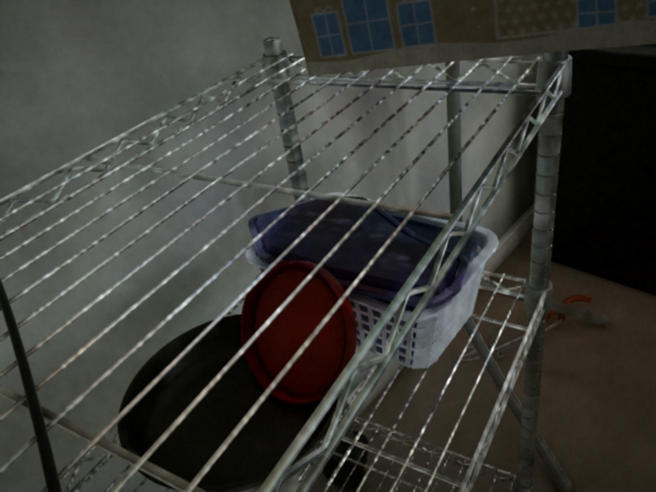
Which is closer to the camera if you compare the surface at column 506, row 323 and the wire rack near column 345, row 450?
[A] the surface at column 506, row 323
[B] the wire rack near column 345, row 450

A

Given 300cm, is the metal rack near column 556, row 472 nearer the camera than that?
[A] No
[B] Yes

B

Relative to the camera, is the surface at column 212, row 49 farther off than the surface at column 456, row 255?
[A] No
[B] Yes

B

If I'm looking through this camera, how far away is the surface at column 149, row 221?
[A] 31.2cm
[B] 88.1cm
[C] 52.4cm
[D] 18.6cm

B

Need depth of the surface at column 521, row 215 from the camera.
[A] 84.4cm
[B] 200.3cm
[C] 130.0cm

B

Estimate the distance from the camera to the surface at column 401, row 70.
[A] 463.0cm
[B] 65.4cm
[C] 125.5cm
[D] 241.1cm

C

